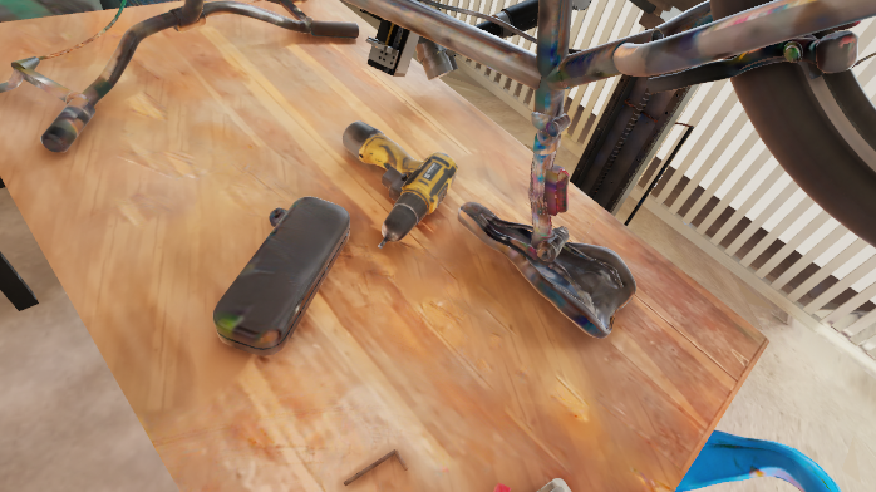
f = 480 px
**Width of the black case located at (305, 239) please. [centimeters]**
8.5

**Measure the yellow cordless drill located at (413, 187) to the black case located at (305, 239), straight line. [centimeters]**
17.3

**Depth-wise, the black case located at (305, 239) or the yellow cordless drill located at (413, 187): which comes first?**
black case

